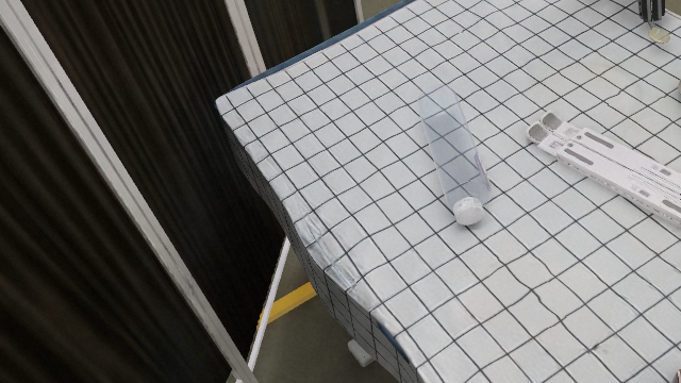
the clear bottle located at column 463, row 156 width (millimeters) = 60
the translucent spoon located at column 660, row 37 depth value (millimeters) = 1012
